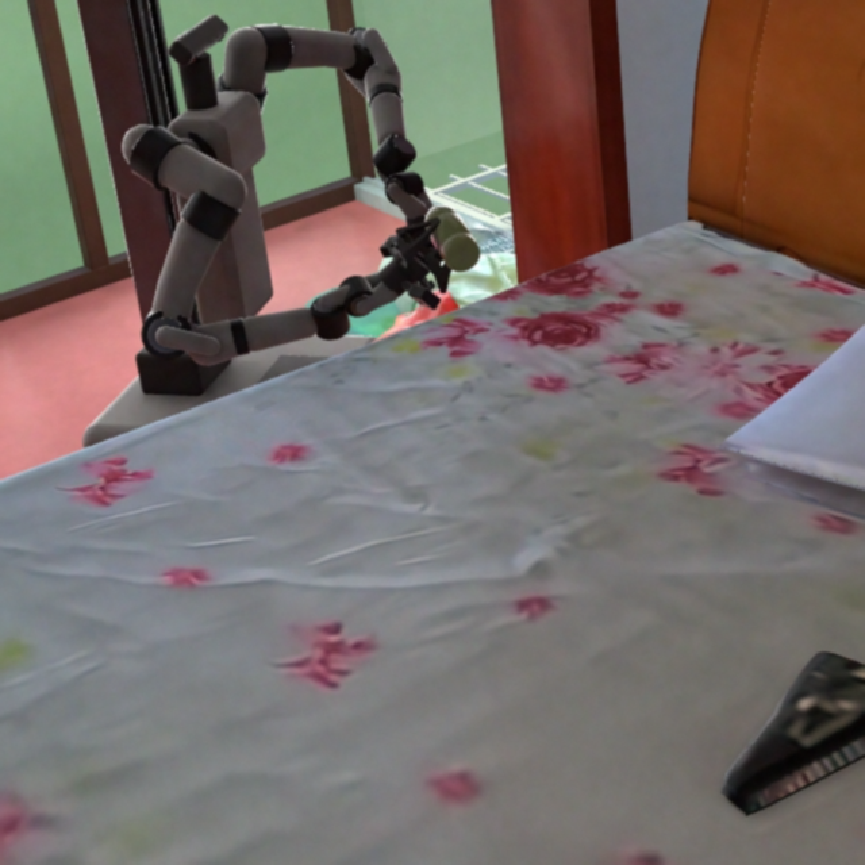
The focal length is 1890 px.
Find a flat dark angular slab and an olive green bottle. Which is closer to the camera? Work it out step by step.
Flat dark angular slab: at (810, 721), depth ≈ 198.7 cm
Olive green bottle: at (448, 237), depth ≈ 321.2 cm
Compare the depths: 198.7 < 321.2
Answer: flat dark angular slab
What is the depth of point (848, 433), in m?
2.396
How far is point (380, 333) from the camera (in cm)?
417.1
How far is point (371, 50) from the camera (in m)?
3.577
